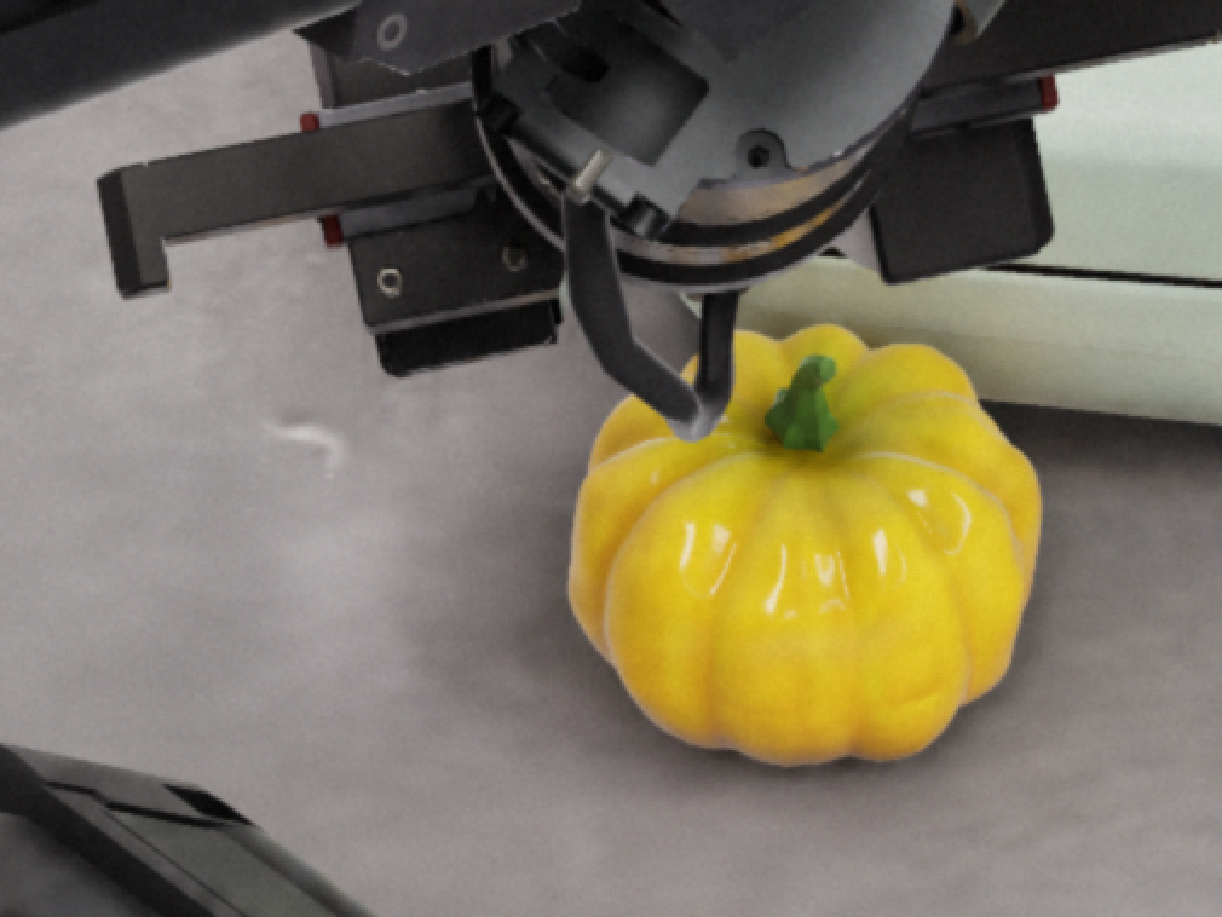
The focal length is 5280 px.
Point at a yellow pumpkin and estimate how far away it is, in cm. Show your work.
Position in the image: (840, 494)
Edges: (578, 494), (1030, 594)
Apparent size = √((1030 - 578)² + (594 - 494)²) = 463 px
Real size ≈ 8.0 cm
Depth = focal length × real size / apparent size = 5280 × 8.0 / 463 = 91.2 cm
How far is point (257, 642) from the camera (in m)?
0.964
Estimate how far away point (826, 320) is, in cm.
95.3
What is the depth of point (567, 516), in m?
0.981
